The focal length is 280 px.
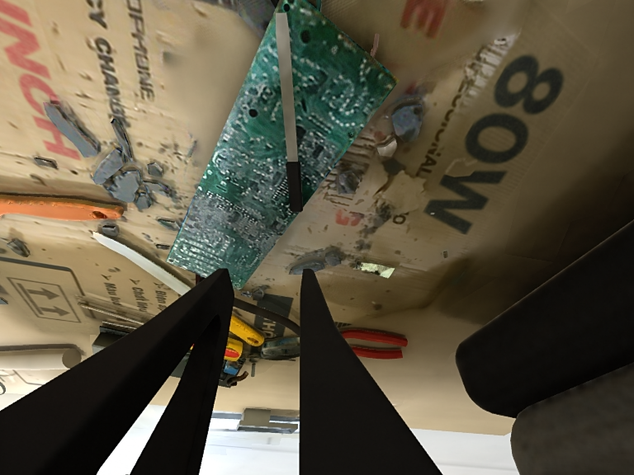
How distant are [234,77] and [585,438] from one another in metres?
0.318

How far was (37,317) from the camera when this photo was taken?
0.356 metres

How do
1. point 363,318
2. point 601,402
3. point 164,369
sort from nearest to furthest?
1. point 164,369
2. point 601,402
3. point 363,318

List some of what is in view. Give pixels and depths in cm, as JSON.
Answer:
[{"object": "yellow handled knife", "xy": [163, 276], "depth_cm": 29.1}, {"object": "pliers", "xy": [269, 352], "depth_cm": 37.5}, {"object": "orange paint brush", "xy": [45, 204], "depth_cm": 23.0}, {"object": "green circuit board", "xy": [338, 101], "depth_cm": 15.7}]

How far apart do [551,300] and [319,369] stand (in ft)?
0.793

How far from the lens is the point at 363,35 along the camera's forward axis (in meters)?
0.161

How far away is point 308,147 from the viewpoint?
17.5 centimetres

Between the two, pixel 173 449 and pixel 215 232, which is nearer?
pixel 173 449

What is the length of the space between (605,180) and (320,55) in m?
0.238

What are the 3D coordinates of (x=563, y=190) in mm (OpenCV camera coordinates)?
(197, -38, 221)

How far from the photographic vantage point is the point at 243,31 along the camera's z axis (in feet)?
0.530

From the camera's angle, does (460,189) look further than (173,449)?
Yes

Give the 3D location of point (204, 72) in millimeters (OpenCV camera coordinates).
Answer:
(-71, -105, 175)

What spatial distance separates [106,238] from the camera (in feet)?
0.852

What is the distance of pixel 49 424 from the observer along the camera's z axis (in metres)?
0.037

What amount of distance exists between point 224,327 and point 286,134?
4.74 inches

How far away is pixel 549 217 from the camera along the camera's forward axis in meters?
0.238

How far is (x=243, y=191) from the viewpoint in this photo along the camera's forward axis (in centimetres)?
19.7
